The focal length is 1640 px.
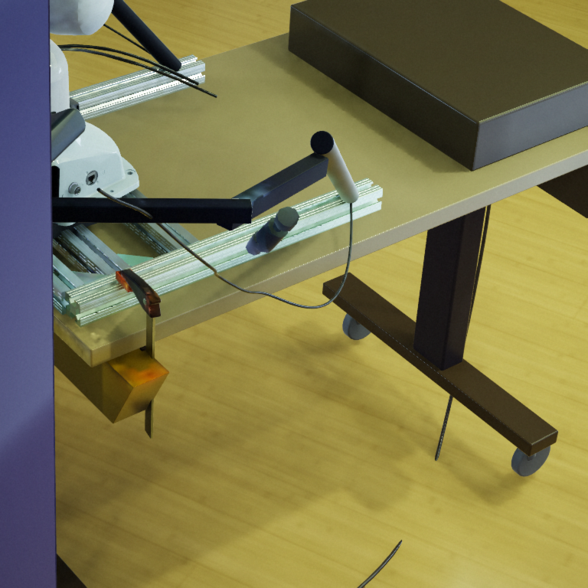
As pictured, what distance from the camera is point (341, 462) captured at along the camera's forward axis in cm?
317.8

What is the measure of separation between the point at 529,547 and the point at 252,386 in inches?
26.54

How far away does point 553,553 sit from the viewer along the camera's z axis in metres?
3.016

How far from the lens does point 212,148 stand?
260.2 centimetres

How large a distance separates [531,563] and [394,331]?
553mm

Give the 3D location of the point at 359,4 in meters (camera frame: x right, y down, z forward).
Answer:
(0.114, -0.503, 2.842)

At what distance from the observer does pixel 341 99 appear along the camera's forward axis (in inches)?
108.35

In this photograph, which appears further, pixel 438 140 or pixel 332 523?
pixel 332 523

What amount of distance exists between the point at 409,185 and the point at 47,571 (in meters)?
1.162

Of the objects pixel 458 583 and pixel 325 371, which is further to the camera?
pixel 325 371

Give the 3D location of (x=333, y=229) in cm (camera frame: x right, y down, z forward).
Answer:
(5.9, -9.6, 243.4)

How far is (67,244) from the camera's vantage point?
2.315 meters

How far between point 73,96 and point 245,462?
0.869 metres

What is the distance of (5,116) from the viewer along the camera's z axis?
4.005 feet

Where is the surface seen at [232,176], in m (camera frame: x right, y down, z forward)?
(-0.096, -0.182, 2.538)

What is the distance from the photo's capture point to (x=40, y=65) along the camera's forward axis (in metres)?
1.240

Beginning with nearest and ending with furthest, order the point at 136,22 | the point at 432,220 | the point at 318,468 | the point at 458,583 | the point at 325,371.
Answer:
the point at 432,220 → the point at 136,22 → the point at 458,583 → the point at 318,468 → the point at 325,371

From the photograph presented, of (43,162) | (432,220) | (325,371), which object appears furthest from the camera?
(325,371)

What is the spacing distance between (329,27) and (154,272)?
705mm

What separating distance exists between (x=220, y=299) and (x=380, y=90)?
0.596 metres

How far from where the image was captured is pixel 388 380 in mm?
3395

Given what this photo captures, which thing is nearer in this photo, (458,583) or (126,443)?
(458,583)

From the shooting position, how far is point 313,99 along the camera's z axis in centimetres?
274.7
